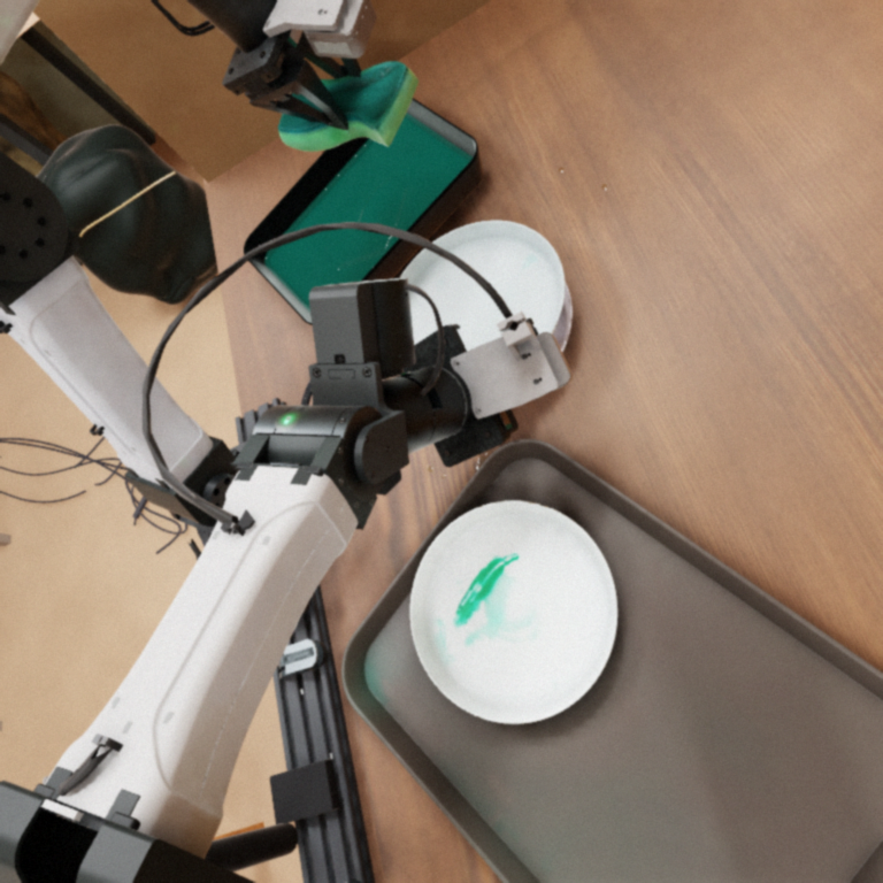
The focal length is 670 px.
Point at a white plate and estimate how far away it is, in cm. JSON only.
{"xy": [507, 563], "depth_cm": 60.4}
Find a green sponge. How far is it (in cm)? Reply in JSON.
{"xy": [377, 106], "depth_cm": 57.3}
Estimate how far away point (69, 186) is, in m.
1.595
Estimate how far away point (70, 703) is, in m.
1.786
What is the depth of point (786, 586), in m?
0.519
